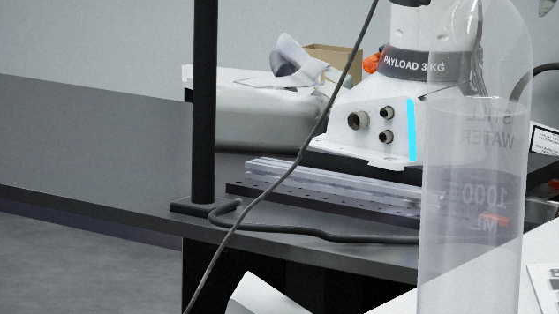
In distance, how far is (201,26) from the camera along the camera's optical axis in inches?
73.41

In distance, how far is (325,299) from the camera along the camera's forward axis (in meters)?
2.120

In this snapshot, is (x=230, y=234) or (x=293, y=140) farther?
(x=293, y=140)

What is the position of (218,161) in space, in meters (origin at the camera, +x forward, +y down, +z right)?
(2.178, 0.007, -0.082)

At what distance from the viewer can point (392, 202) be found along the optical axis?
6.334 ft

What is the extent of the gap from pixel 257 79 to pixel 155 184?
335 millimetres

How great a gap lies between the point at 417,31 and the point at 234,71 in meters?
1.050

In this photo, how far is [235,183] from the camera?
6.593 feet

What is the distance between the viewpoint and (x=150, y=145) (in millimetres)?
2261

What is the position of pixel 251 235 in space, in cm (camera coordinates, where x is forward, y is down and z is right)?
(183.3, 8.8, -3.2)

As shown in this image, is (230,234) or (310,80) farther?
(310,80)

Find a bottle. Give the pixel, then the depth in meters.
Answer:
(463, 273), 1.113 meters

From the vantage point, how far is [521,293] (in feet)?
4.392

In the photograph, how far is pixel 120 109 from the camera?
8.200ft

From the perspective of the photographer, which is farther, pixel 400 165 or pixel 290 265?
pixel 290 265

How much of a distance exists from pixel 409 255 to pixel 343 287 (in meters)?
0.395

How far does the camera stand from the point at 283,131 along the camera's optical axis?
220.3cm

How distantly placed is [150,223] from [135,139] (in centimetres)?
40.5
